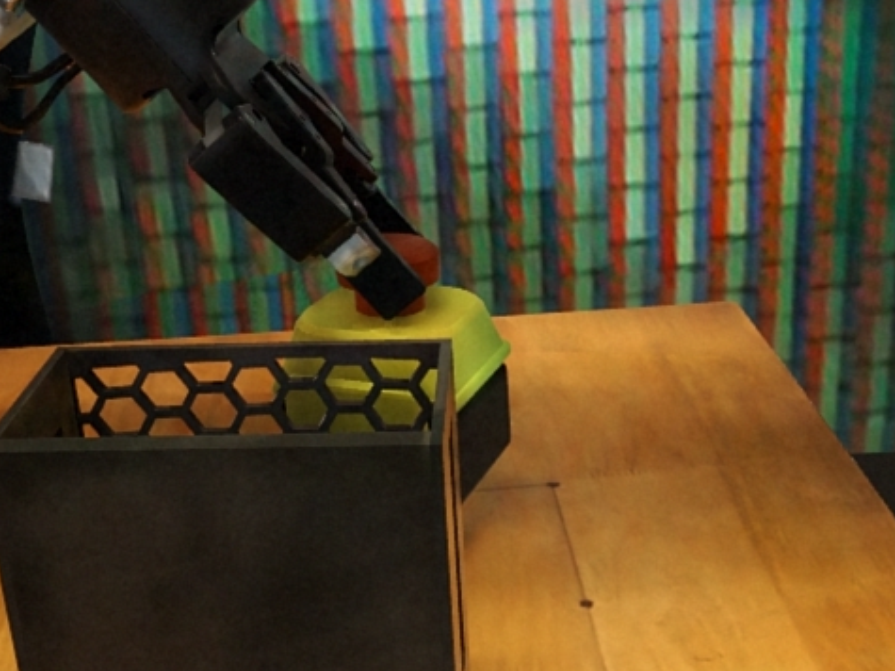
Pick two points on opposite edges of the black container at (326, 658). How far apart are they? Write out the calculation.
Physical span ≈ 13.7 cm
Opposite edges: (0, 585), (464, 575)
Span in pixels = √((464 - 0)² + (585 - 575)²) = 464 px
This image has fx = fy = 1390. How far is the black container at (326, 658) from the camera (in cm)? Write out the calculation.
Depth = focal length × physical span / span in pixels = 1390 × 13.7 / 464 = 41.0 cm
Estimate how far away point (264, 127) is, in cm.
49.9
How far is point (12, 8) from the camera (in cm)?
51.7
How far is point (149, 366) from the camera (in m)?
0.462
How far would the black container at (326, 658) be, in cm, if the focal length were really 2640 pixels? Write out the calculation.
Depth = focal length × physical span / span in pixels = 2640 × 13.7 / 464 = 77.9 cm
